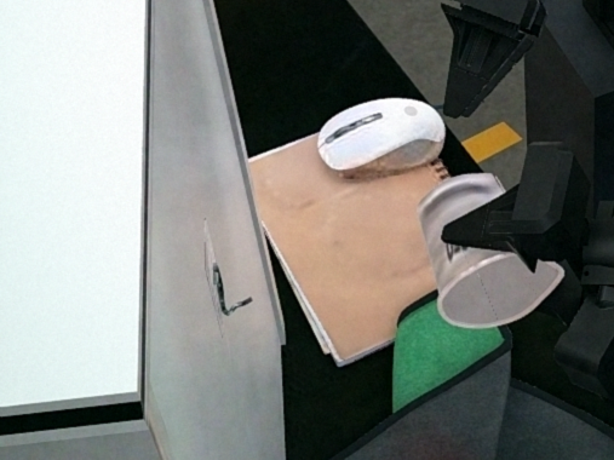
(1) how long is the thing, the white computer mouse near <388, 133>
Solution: 0.10 meters
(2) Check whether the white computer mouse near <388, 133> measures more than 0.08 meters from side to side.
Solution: no
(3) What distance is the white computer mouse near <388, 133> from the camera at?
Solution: 1.36 meters
